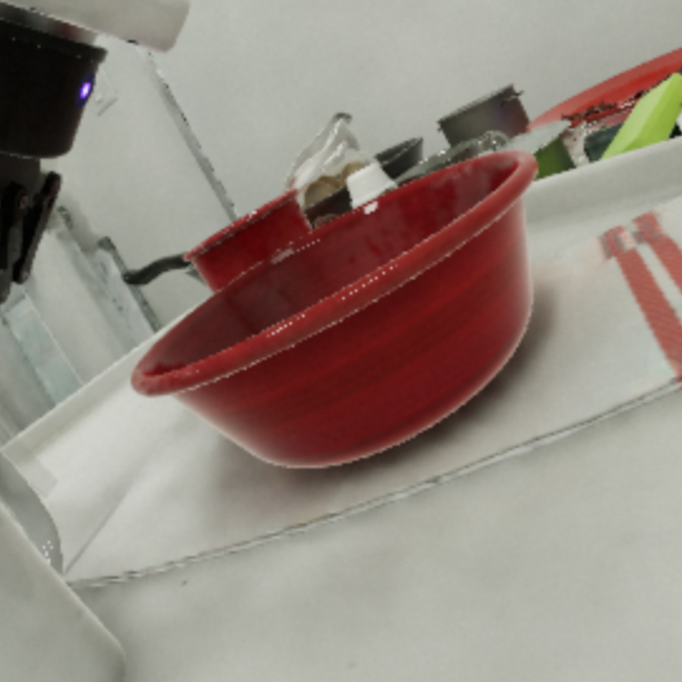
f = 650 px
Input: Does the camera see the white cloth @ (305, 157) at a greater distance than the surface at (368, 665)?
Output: yes
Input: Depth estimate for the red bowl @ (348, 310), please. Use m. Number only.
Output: 0.156
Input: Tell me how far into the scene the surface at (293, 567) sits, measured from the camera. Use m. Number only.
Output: 0.181
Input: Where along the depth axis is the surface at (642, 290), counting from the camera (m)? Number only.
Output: 0.204
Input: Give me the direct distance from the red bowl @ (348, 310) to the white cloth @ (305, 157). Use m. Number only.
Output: 0.586
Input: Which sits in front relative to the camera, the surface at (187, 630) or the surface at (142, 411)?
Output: surface at (187, 630)
